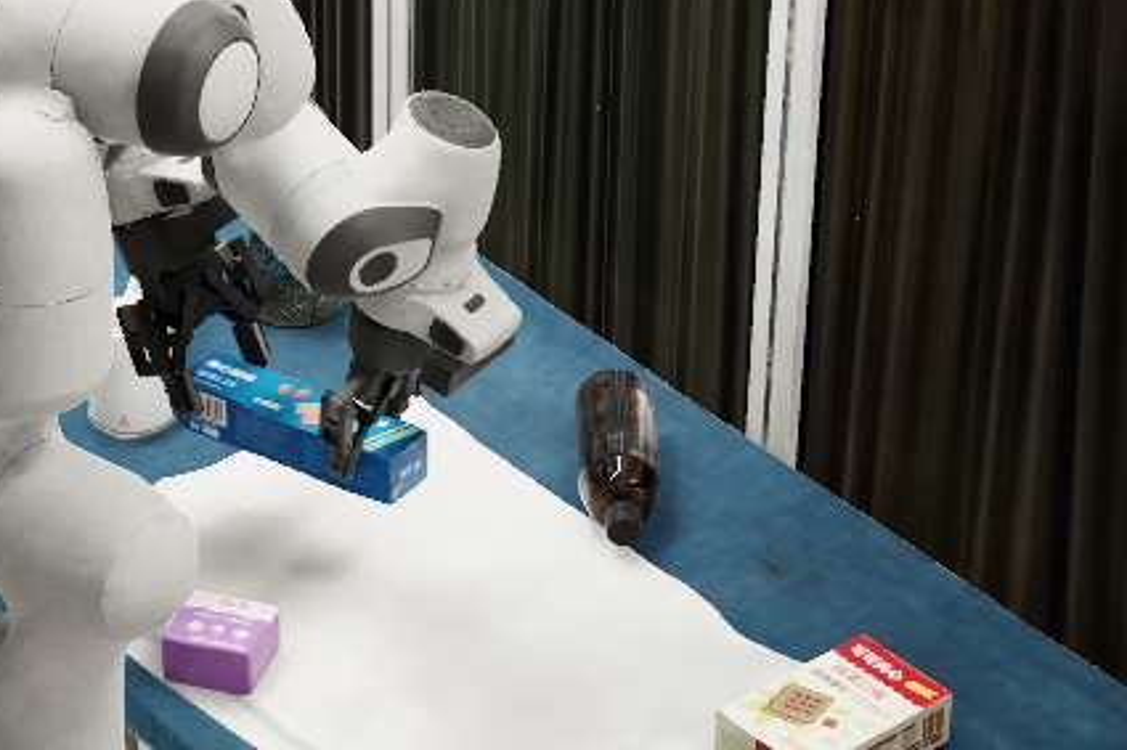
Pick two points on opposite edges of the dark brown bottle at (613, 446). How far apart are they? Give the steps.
Actual size ≈ 6.4 cm
Opposite edges: (578, 449), (657, 444)
Size in the image = sqrt((657 - 578)^2 + (449 - 444)^2) = 79 px
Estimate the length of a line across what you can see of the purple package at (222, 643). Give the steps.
Actual size ≈ 8.9 cm
Opposite edges: (164, 632), (275, 654)
Size in the image = sqrt((275 - 164)^2 + (654 - 632)^2) = 113 px
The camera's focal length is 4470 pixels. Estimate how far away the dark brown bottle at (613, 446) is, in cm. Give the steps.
Depth = focal length * actual size / size in the image = 4470 * 6.4 / 79 = 362.1 cm
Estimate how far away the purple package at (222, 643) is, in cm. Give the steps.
Depth = focal length * actual size / size in the image = 4470 * 8.9 / 113 = 352.1 cm
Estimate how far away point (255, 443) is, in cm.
350.3
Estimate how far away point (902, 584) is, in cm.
353.4
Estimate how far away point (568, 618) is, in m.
3.483
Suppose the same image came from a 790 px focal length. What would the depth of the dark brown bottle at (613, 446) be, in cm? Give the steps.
Depth = focal length * actual size / size in the image = 790 * 6.4 / 79 = 64.0 cm
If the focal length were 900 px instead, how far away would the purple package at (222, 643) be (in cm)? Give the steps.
Depth = focal length * actual size / size in the image = 900 * 8.9 / 113 = 70.9 cm
